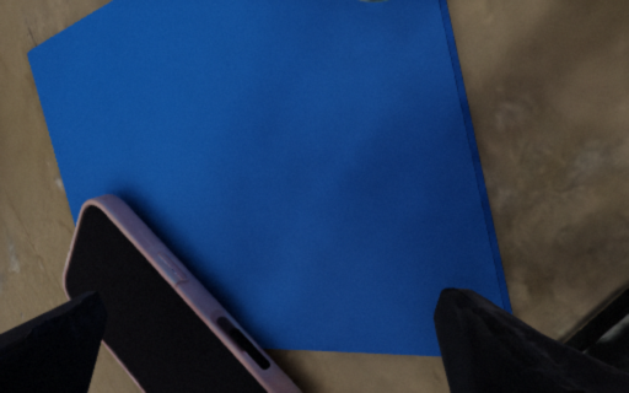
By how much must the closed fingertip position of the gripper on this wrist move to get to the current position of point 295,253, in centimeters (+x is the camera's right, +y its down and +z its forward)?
(0.2, 0.0, 6.8)

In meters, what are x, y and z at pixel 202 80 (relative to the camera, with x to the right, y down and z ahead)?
(-0.045, -0.047, 0.223)

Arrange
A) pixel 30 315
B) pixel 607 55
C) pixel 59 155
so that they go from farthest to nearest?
pixel 30 315 → pixel 59 155 → pixel 607 55

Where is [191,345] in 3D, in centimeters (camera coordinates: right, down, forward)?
(-5.4, 6.5, 24.2)

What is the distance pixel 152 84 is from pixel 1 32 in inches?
5.11

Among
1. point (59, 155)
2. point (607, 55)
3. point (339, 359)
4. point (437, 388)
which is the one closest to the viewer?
point (607, 55)

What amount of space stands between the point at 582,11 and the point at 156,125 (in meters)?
0.173

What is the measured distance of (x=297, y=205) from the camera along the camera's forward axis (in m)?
0.208

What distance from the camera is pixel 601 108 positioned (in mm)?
144

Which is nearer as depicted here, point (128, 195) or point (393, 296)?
point (393, 296)

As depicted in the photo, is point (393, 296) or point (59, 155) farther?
point (59, 155)

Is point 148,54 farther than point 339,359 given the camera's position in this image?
Yes

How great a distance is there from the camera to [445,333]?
0.143m

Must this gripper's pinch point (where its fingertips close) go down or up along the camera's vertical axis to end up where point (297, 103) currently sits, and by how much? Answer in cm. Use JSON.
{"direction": "up", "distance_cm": 5.5}

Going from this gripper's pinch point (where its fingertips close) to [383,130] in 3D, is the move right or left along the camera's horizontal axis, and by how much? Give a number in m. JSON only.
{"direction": "right", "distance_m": 0.032}

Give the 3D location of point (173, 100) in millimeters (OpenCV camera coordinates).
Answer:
(-60, -41, 235)

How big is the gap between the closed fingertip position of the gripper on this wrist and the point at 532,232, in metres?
0.075

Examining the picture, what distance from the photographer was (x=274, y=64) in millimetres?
200

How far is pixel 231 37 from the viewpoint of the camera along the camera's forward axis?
209mm

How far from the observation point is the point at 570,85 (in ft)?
0.483

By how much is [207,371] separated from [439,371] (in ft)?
0.339

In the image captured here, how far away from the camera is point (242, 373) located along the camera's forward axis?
0.743ft

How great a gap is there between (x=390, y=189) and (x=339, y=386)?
8.5cm

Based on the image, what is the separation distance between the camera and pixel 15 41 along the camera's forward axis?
301 millimetres

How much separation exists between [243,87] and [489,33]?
94 mm

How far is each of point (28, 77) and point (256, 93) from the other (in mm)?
164

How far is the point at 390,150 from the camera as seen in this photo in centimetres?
18.1
